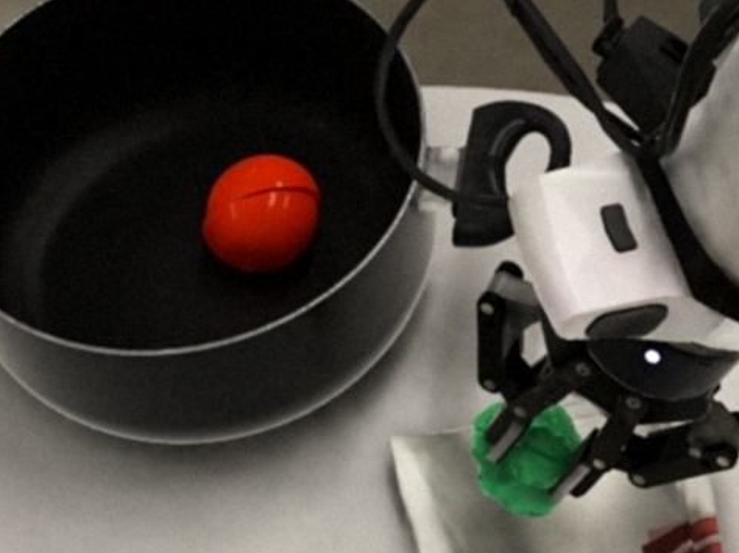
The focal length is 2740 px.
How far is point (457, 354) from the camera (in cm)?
137.1
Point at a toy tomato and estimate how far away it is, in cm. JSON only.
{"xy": [281, 215], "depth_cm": 136.6}
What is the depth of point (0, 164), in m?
1.41
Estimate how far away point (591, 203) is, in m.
1.05
